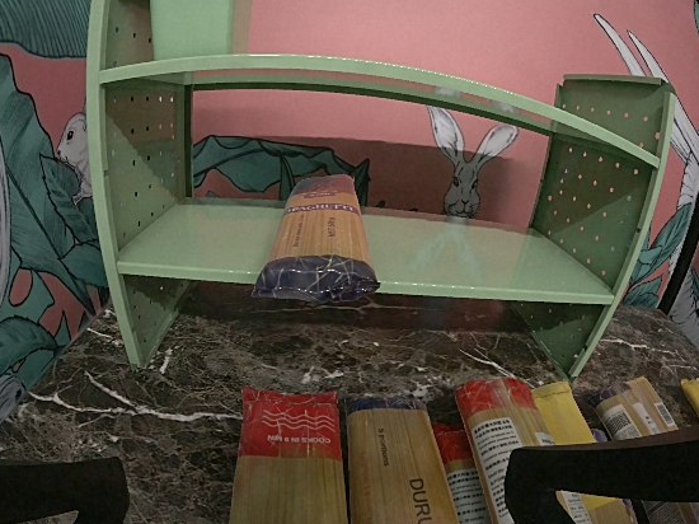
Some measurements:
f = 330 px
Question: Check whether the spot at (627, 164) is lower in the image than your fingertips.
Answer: no

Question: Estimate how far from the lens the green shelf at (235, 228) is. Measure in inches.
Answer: 12.4 inches

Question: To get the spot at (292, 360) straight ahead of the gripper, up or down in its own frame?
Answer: down

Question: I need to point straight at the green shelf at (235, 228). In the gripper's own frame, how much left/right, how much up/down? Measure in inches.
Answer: 2.7 inches left; 4.4 inches up

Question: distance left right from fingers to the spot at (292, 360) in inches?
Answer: 0.6 inches left

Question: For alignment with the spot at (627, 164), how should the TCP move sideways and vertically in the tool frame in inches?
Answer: 13.5 inches right; 7.0 inches up

